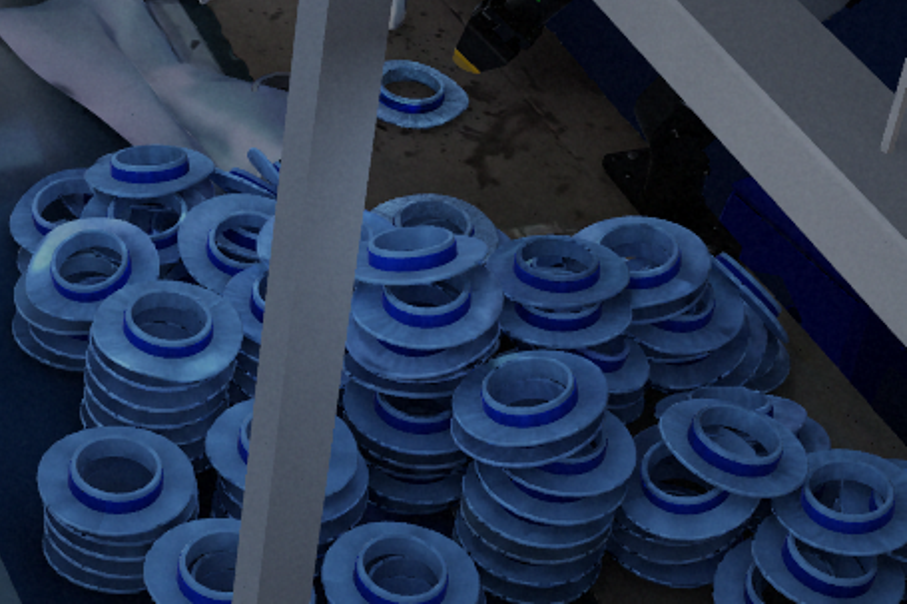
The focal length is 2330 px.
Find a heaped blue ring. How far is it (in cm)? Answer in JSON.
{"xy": [136, 266], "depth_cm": 224.5}
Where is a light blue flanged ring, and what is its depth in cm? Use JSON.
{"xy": [445, 106], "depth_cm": 267.6}
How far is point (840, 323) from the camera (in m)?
3.034
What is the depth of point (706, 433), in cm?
210.2
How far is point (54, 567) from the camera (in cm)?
202.0
